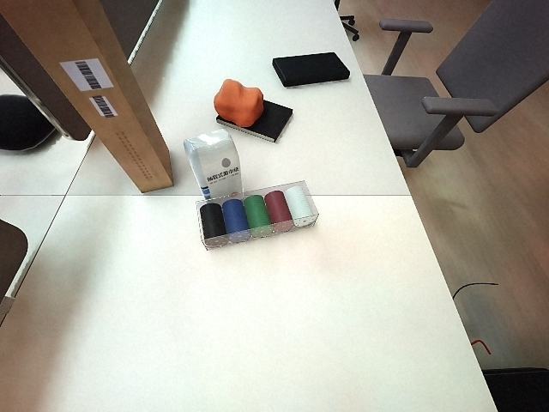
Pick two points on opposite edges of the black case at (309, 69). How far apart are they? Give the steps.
Real size: about 21.5 cm
Opposite edges: (276, 73), (345, 65)
Size in the image = sqrt((345 - 276)^2 + (73 - 65)^2) = 69 px
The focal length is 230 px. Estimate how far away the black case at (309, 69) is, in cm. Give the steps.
Depth = focal length * real size / size in the image = 230 * 21.5 / 69 = 71.7 cm
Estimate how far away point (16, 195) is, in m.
0.442
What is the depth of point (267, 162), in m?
0.519
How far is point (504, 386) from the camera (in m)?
0.865
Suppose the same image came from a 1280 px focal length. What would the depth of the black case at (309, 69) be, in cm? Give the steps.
Depth = focal length * real size / size in the image = 1280 * 21.5 / 69 = 398.8 cm
